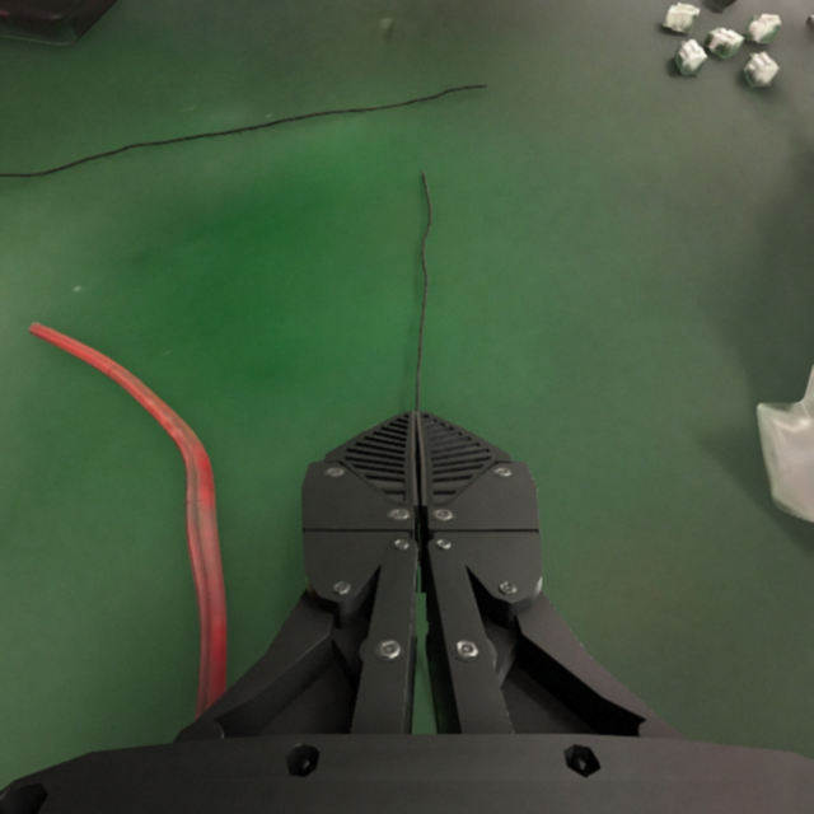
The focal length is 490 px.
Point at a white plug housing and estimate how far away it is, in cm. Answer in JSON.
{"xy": [692, 60], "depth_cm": 29.4}
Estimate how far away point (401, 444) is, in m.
0.149
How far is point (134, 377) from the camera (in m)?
0.209
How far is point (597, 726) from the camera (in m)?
0.072
